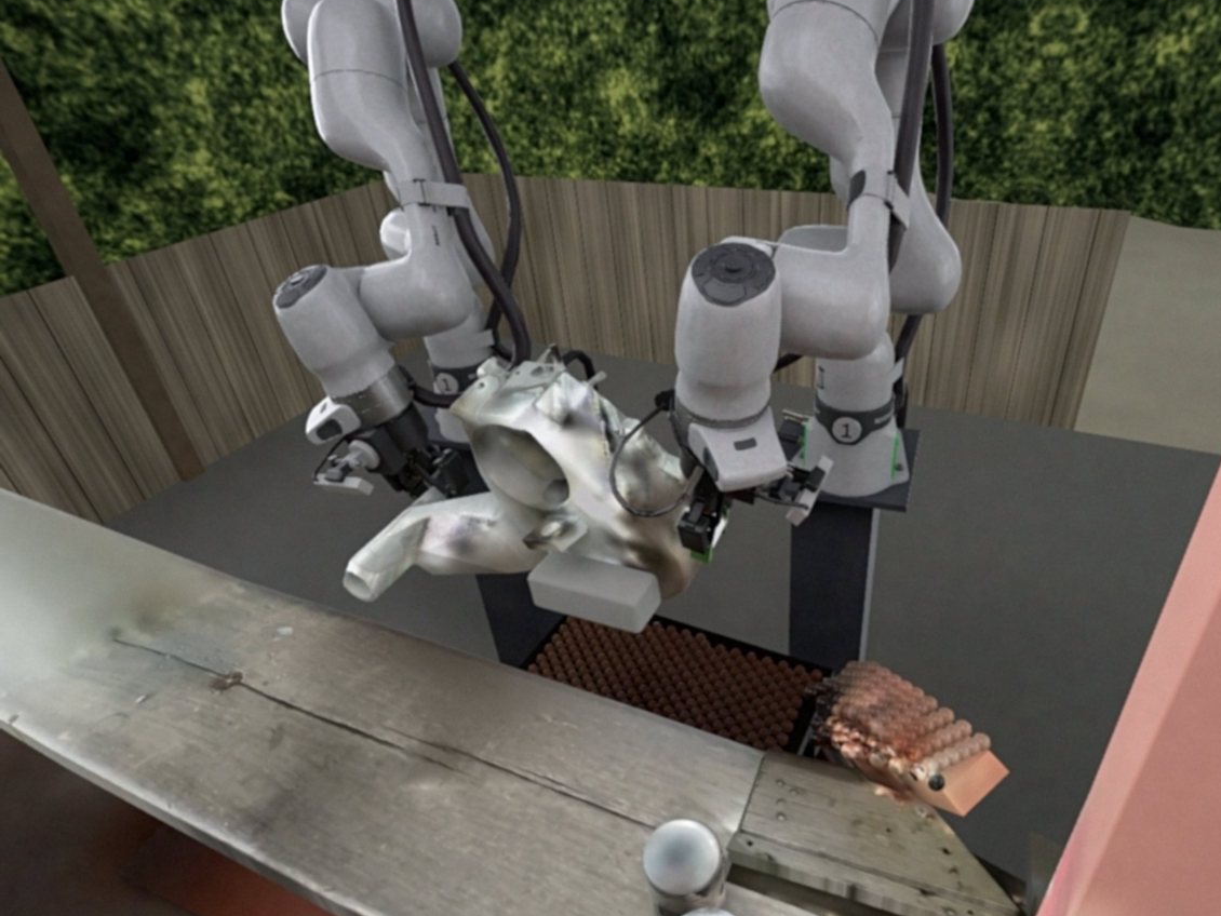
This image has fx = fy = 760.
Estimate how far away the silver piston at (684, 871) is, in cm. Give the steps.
Real size ≈ 6.5 cm
Opposite edges: (646, 880), (722, 864)
Apparent size = √((722 − 646)² + (880 − 864)²) = 78 px
Depth = focal length × real size ÷ apparent size = 760 × 6.5 ÷ 78 = 63.3 cm
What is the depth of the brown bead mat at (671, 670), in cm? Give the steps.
Real size ≈ 44.9 cm
Opposite edges: (562, 634), (797, 713)
Apparent size = √((797 − 562)² + (713 − 634)²) = 248 px
Depth = focal length × real size ÷ apparent size = 760 × 44.9 ÷ 248 = 137.6 cm
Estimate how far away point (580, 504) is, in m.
0.855
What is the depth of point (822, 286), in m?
0.662
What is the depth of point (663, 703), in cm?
123.9
